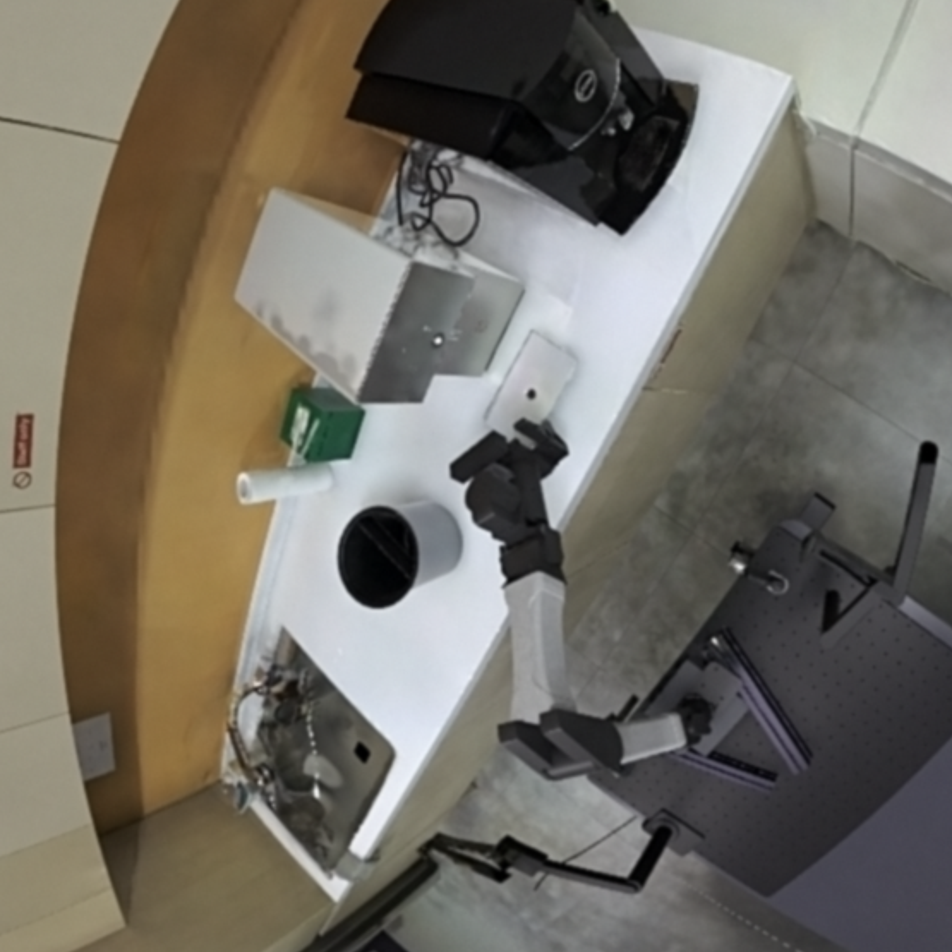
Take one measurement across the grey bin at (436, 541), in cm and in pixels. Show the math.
Physical size ≈ 14.7 cm
Edge pixels: (408, 504), (444, 576)
Size in pixels = √((444 − 408)² + (576 − 504)²) = 80 px
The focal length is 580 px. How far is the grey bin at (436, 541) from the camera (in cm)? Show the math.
Depth = focal length × physical size ÷ size in pixels = 580 × 14.7 ÷ 80 = 106.6 cm
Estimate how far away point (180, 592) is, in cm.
114.3
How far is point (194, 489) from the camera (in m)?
1.05
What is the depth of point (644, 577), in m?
1.80
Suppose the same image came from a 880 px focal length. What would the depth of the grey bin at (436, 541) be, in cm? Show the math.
Depth = focal length × physical size ÷ size in pixels = 880 × 14.7 ÷ 80 = 161.7 cm
